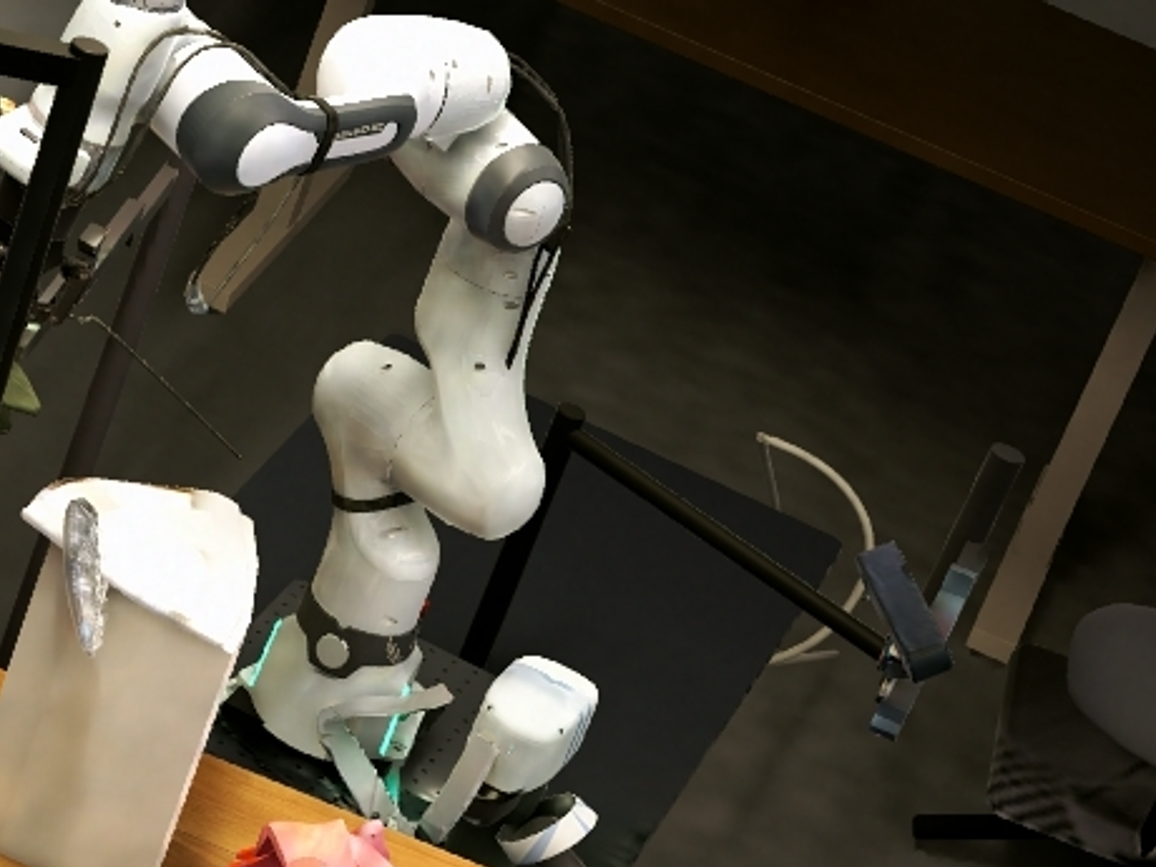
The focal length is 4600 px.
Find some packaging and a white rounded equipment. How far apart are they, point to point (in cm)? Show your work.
Packaging: at (79, 777), depth ≈ 398.7 cm
White rounded equipment: at (513, 714), depth ≈ 434.7 cm
Offset across the image ≈ 40.0 cm
Depth offset = 434.7 − 398.7 = 36.0 cm
Distance = √(offset across the image² + depth offset²) = √(40.0² + 36.0²) = 53.8 cm
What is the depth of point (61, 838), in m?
4.02
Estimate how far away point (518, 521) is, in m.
4.34
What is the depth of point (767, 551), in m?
5.31
